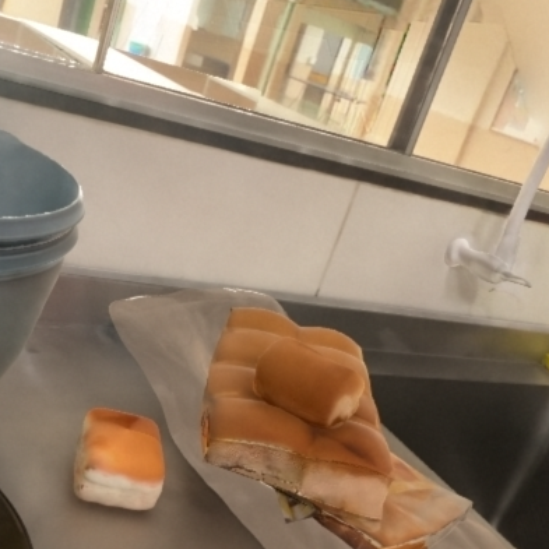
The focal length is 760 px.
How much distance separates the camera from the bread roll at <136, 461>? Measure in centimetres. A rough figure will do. Approx. 57 centimetres.
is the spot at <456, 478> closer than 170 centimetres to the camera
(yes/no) Yes.
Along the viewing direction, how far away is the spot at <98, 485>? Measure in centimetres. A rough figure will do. Approx. 56 centimetres.
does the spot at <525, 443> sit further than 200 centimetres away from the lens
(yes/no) No.
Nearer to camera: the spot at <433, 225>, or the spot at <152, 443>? The spot at <152, 443>.
